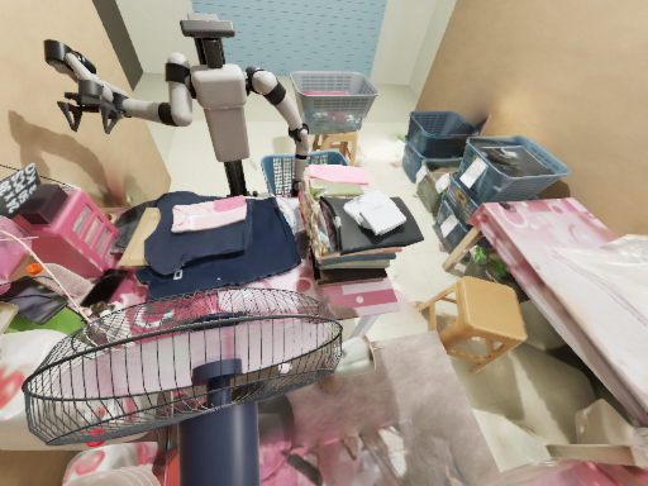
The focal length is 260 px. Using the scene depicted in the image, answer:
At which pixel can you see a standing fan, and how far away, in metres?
[233,423], 0.383 metres

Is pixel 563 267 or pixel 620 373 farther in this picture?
pixel 563 267

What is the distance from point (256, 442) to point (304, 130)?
117.3 cm

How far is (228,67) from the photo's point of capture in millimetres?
1015

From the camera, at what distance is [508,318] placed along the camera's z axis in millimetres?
1200

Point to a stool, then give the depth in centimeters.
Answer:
[485, 315], 119.5 centimeters

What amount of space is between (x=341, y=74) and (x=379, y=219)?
178.6 cm

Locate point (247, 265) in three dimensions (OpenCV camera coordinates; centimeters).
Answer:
(-30.6, 8.8, 101.9)

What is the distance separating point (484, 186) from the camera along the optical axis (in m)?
1.563

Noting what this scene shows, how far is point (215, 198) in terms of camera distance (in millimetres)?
1198

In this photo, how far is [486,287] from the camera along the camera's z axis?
50.85 inches

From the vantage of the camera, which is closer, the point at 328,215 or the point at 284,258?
the point at 328,215

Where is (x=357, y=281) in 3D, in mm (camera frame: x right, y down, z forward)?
(135, 155, 1024)

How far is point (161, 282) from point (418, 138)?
2.209 metres

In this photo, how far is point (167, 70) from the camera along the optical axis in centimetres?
96.3

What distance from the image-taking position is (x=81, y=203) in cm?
83.9

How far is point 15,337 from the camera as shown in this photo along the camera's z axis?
1.929ft

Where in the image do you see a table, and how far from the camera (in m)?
(573, 313), 1.091 m

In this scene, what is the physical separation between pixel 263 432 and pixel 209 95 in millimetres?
1347

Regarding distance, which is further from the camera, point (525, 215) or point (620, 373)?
point (525, 215)

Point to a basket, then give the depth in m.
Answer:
[341, 120], 1.952 m
